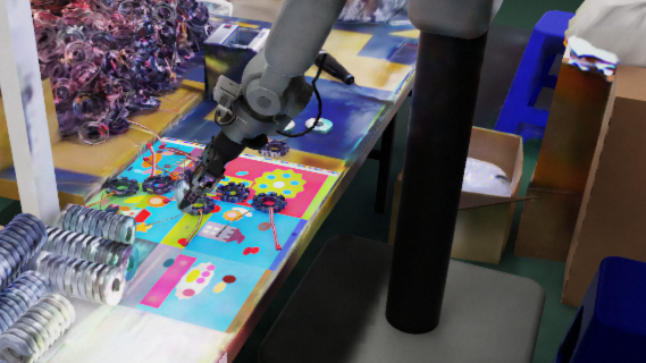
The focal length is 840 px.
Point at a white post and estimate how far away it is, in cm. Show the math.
Pixel: (16, 41)
Endpoints: (1, 89), (41, 82)
Apparent size = √((41 - 1)² + (89 - 82)²) = 41 px
True size ≈ 6.5 cm
Distance from the camera = focal length × true size / apparent size = 840 × 6.5 / 41 = 133.2 cm
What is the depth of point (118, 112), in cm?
178.5
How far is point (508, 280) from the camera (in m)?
2.148
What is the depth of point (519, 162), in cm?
273.5
